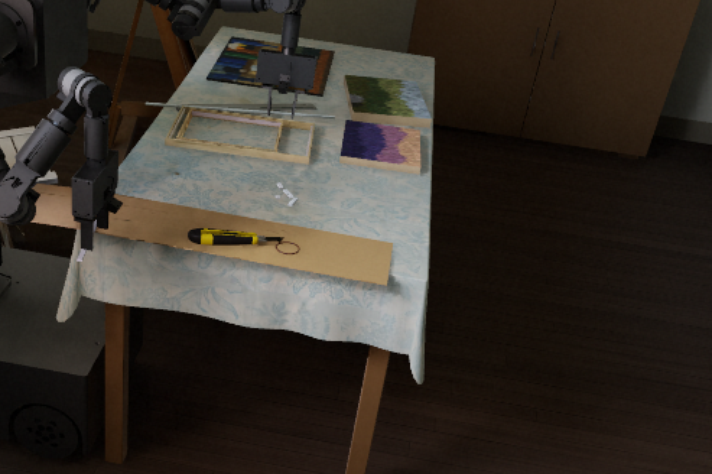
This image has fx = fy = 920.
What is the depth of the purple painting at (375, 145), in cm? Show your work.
Physical size ≈ 21.9 cm
Edge pixels: (342, 141), (420, 152)
Size in pixels = √((420 - 342)² + (152 - 141)²) = 79 px
Distance from the camera = focal length · physical size / size in pixels = 920 · 21.9 / 79 = 255.0 cm
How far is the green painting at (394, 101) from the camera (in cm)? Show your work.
Physical size ≈ 24.9 cm
Edge pixels: (346, 97), (425, 104)
Size in pixels = √((425 - 346)² + (104 - 97)²) = 79 px
Distance from the camera = focal length · physical size / size in pixels = 920 · 24.9 / 79 = 290.0 cm
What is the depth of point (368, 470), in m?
2.622
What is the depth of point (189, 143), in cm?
247.3
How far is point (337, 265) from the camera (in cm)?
203.1
